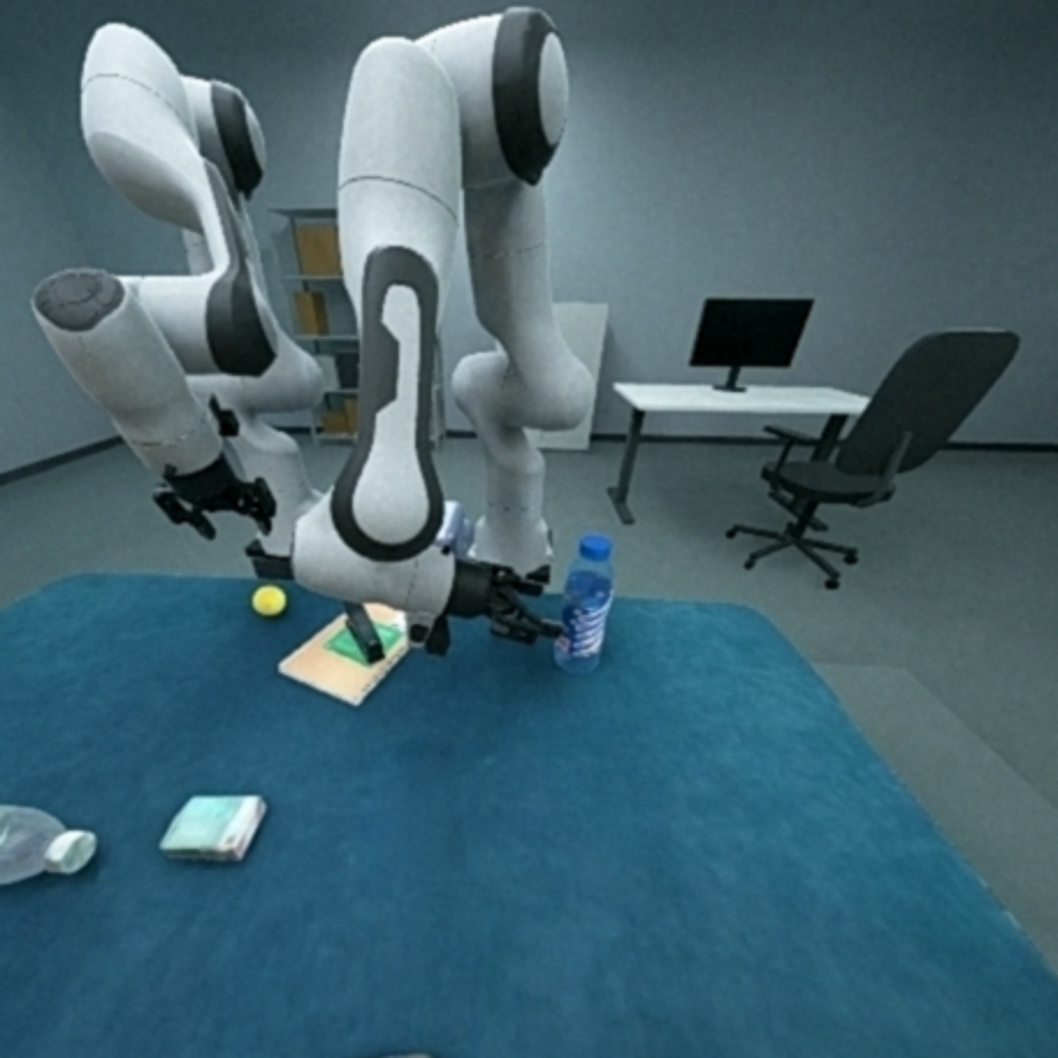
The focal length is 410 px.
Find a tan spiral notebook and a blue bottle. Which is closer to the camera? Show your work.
Tan spiral notebook: pixel (321, 664), depth ≈ 62.6 cm
Blue bottle: pixel (578, 611), depth ≈ 55.7 cm
Depths: 55.7 < 62.6
Closer to the camera: blue bottle
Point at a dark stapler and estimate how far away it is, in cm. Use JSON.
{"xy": [372, 655], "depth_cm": 61.8}
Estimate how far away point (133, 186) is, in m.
0.472
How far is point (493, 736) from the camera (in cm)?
53.2
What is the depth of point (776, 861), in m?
0.413
